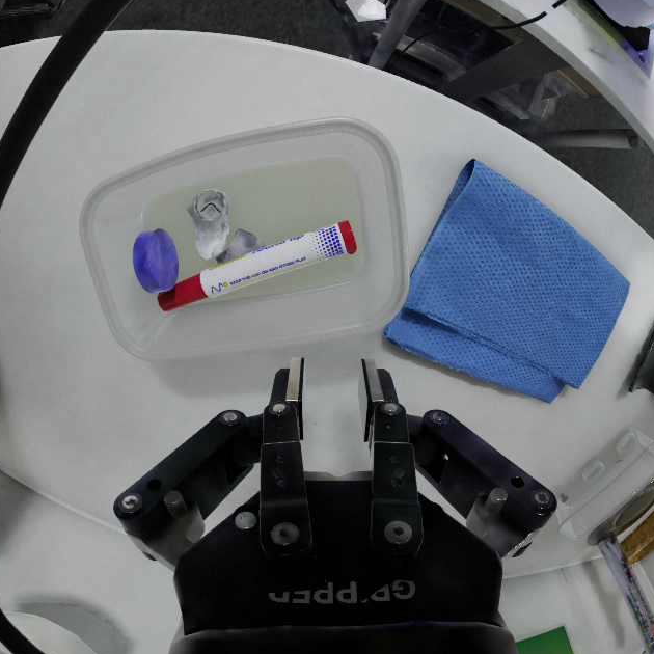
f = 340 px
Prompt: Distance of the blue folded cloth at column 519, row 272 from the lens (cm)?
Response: About 21.1 centimetres

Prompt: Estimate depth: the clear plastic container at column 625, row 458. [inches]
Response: About 10.7 inches

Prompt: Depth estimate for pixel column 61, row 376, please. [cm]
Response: About 25.3 centimetres

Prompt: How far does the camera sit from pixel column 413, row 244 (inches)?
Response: About 8.3 inches

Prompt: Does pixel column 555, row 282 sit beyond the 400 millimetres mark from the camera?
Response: No

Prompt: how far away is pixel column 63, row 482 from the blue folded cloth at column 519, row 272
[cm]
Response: About 56.7 centimetres

